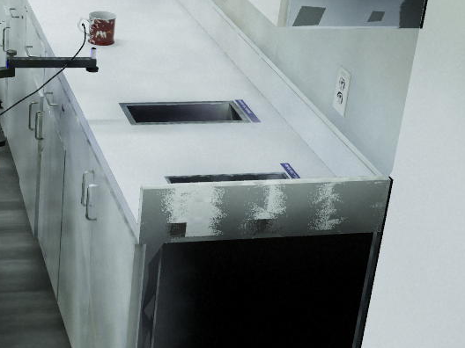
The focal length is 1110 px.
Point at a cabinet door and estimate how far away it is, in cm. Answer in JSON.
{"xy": [48, 241], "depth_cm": 375.2}
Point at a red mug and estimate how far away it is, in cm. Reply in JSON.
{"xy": [97, 22], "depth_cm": 362.3}
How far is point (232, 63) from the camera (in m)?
3.596
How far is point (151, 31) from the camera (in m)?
3.839
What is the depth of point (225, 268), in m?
2.642
